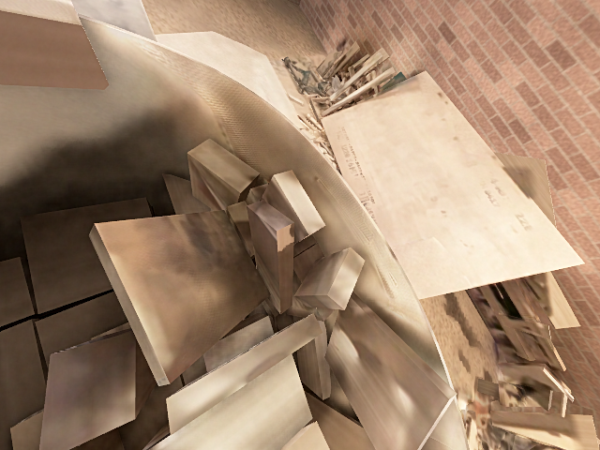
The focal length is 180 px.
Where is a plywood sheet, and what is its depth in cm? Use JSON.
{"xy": [434, 212], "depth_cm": 150.5}
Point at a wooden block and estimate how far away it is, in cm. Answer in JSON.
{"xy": [274, 264], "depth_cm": 15.1}
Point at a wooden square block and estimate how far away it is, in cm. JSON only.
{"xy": [187, 255], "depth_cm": 14.1}
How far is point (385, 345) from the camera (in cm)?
12.5
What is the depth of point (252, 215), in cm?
14.5
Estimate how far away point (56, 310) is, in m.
0.17
